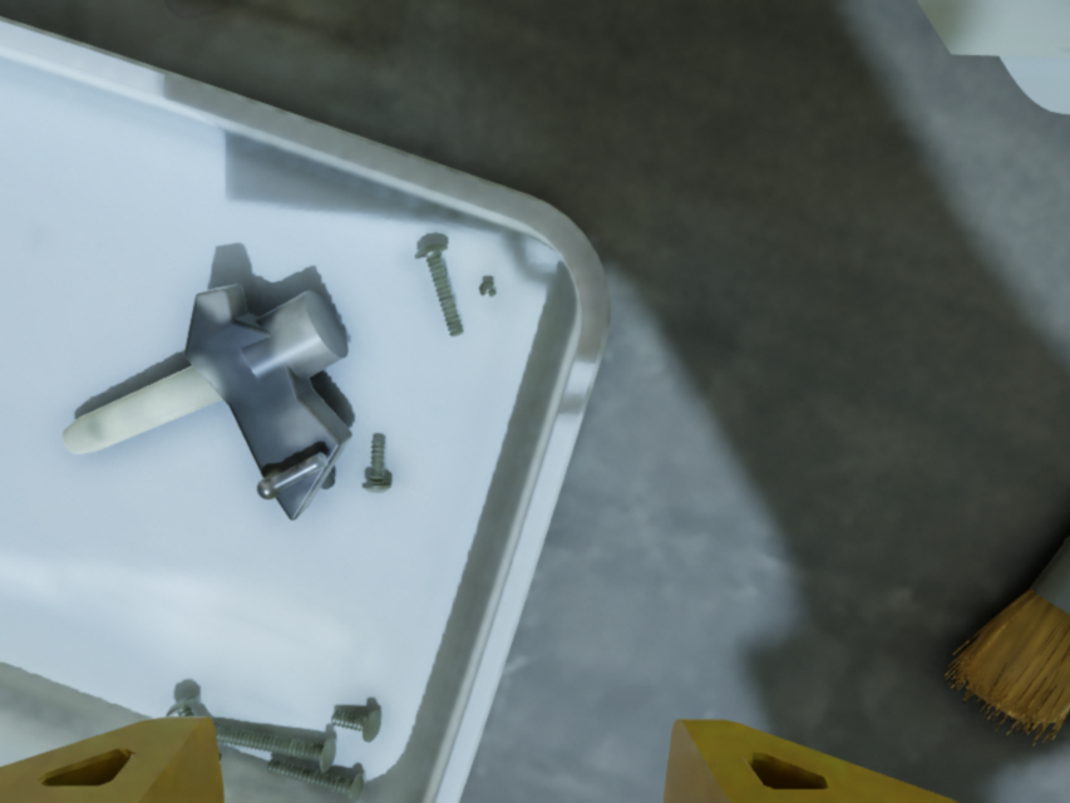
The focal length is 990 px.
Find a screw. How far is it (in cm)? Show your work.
Position in the image: (301, 772)
Endpoints: (268, 772), (363, 790)
Span in the image = √((363 − 268)² + (790 − 772)²) = 97 px
Actual span ≈ 2.4 cm
Distance from the camera = focal length × actual span ÷ span in the image = 990 × 2.4 ÷ 97 = 24.5 cm
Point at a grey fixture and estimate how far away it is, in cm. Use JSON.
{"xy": [286, 353], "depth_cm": 20.7}
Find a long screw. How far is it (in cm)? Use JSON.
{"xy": [432, 249], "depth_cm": 20.7}
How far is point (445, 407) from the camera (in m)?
0.220
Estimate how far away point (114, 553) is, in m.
0.240
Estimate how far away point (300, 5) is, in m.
0.211
